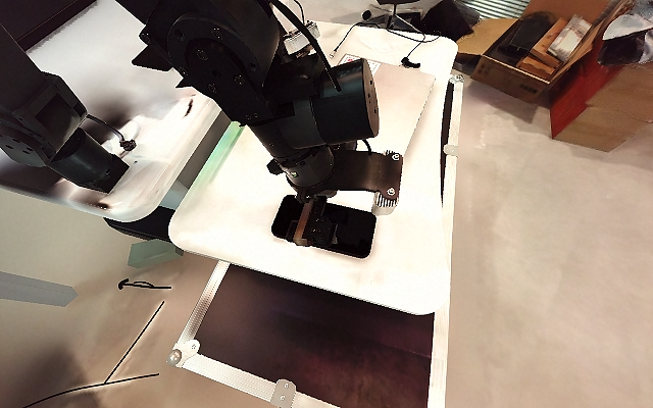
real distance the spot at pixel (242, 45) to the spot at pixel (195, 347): 555 mm
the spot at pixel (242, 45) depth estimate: 149 mm
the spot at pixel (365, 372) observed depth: 473 mm
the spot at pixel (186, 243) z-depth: 412 mm
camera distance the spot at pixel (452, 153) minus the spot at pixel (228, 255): 319 mm
